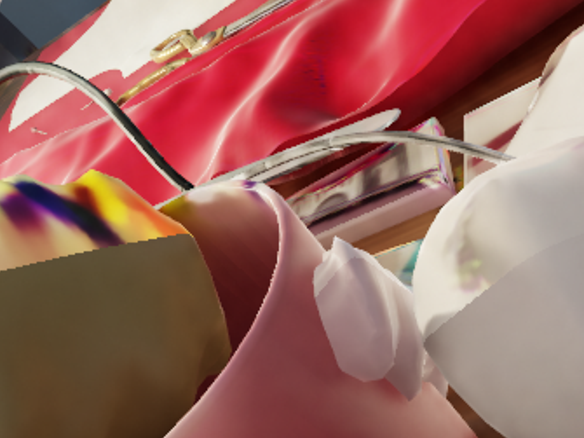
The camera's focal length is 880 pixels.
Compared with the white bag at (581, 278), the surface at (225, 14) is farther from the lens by 53.4 centimeters.
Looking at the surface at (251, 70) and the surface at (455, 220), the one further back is the surface at (251, 70).
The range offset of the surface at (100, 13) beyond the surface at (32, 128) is 18.5 centimeters.
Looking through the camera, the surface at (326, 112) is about 42.8 centimeters away.
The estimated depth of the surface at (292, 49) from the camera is 46.4 centimeters.
